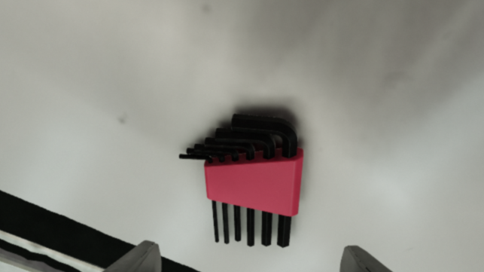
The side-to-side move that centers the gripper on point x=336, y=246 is three centimetres to the right.
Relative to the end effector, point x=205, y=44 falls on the left.
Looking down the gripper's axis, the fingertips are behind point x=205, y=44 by four centimetres.
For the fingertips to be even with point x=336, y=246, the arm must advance three centimetres.
